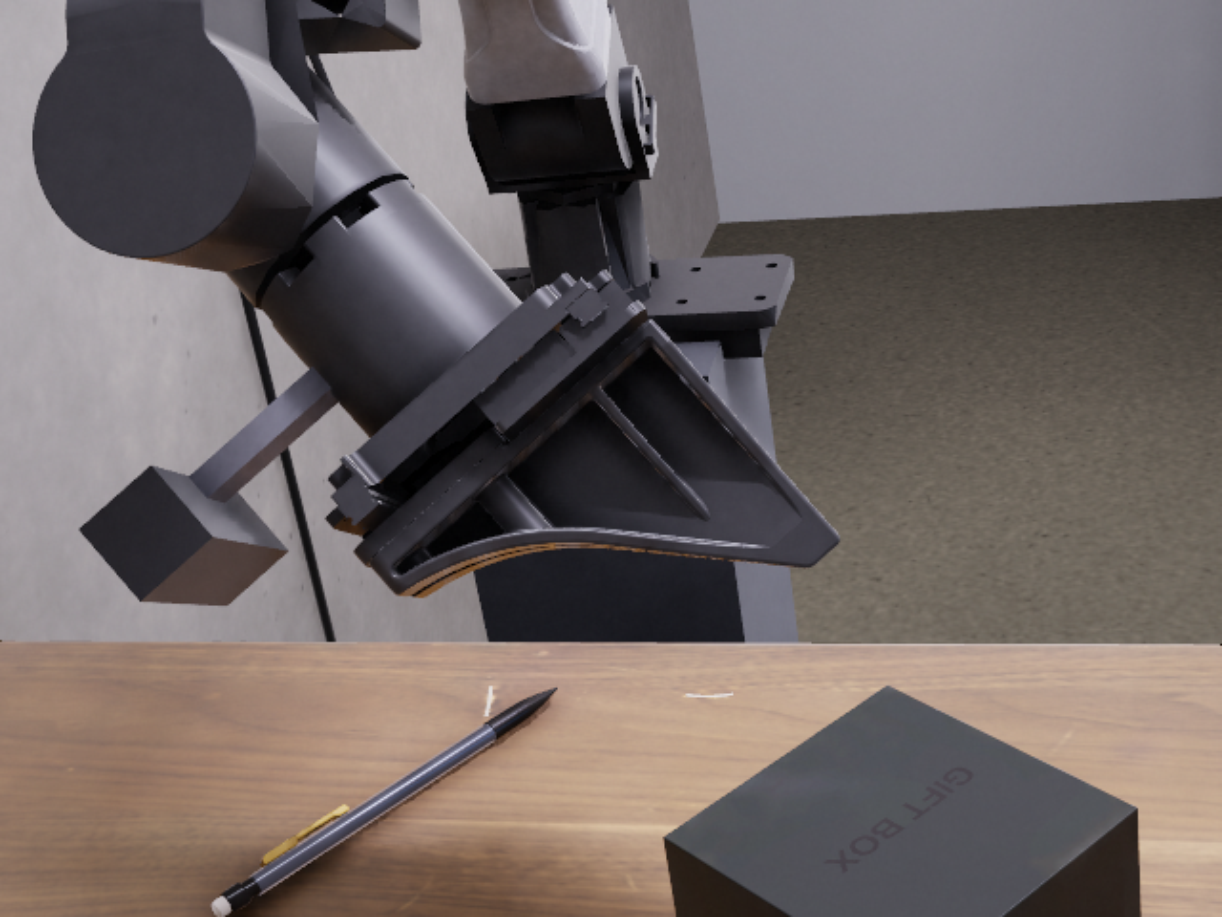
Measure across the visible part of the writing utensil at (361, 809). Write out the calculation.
Real size ≈ 14.3 cm
Opposite edges: (212, 908), (541, 691)
Size in pixels = √((541 − 212)² + (908 − 691)²) = 394 px
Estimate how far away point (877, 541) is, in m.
2.47
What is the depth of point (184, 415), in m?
1.62
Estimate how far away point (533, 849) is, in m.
0.66
